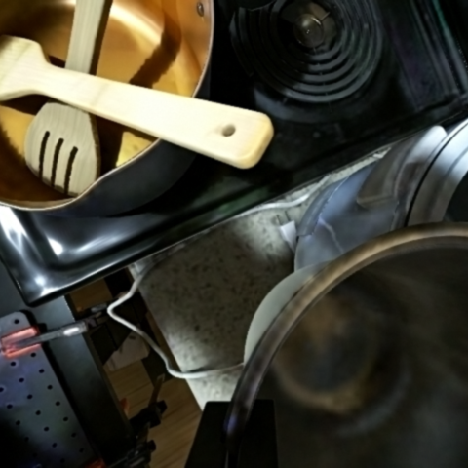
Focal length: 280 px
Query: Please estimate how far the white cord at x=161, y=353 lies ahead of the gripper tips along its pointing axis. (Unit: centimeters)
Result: Still 32.4 cm.
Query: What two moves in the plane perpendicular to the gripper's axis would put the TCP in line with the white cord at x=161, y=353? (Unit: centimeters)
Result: Move 13.9 cm to the left and 11.4 cm down.
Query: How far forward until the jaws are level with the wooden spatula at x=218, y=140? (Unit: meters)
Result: Something like 0.062 m.
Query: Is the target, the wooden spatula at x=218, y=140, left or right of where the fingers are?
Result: Hmm, left.
